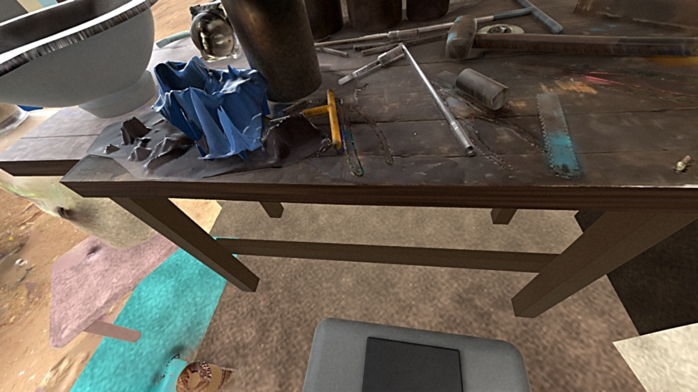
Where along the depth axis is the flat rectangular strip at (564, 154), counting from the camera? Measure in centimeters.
23.4
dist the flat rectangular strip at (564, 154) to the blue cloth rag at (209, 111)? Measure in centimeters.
36.7
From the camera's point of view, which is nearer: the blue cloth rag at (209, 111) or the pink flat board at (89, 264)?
blue cloth rag
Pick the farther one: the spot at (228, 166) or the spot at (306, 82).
spot at (306, 82)
